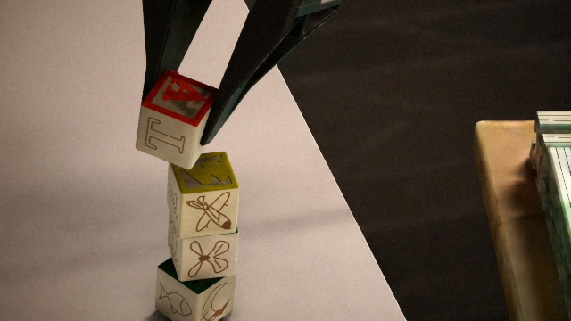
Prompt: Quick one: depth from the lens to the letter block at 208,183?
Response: ~1.090 m

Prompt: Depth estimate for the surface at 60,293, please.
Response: ~1.154 m

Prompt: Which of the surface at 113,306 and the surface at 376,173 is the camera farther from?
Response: The surface at 376,173

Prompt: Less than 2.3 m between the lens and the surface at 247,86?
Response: Yes

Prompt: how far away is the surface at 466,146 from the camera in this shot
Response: ~2.991 m

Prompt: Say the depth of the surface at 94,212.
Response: ~1.206 m

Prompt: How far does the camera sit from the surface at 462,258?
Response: ~2.812 m

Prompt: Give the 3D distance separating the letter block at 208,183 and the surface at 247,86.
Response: ~0.052 m

